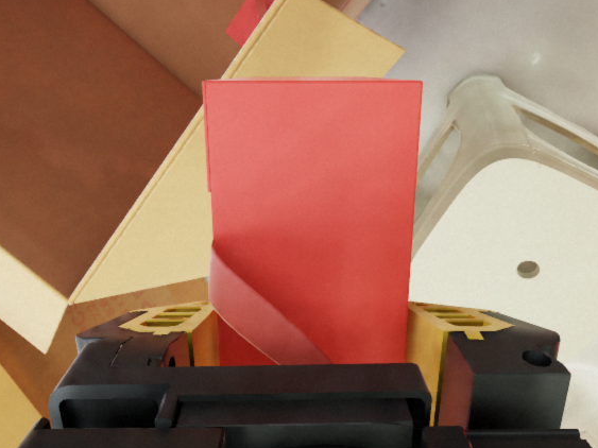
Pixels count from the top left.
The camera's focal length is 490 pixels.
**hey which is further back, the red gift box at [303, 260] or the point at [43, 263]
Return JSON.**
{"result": "point at [43, 263]"}

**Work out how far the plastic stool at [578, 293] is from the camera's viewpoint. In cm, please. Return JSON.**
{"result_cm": 56.0}

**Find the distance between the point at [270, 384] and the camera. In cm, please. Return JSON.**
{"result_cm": 9.1}

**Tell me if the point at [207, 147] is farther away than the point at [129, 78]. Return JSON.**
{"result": false}

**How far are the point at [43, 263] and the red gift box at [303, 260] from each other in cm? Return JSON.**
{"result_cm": 37.4}

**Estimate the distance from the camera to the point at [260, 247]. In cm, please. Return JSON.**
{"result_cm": 14.2}

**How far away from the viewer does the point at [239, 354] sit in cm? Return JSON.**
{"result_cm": 15.2}

